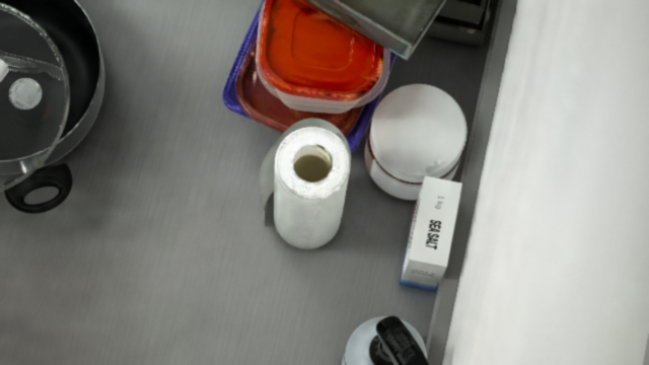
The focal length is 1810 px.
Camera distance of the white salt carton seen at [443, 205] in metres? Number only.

2.10

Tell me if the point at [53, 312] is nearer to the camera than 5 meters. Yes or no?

yes

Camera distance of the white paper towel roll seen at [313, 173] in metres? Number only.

2.14

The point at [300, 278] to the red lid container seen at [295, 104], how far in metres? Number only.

0.23

